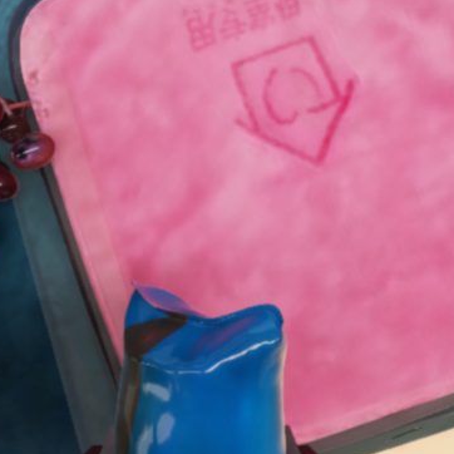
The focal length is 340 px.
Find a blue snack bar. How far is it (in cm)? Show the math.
Position in the image: (231, 437)
Opposite edges: (114, 429), (284, 433)
Span in pixels = √((284 - 114)² + (433 - 429)²) = 170 px
Physical span ≈ 4.2 cm
Depth = focal length × physical span / span in pixels = 340 × 4.2 / 170 = 8.4 cm
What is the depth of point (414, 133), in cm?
19.4
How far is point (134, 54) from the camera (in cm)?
19.3
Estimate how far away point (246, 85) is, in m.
0.20
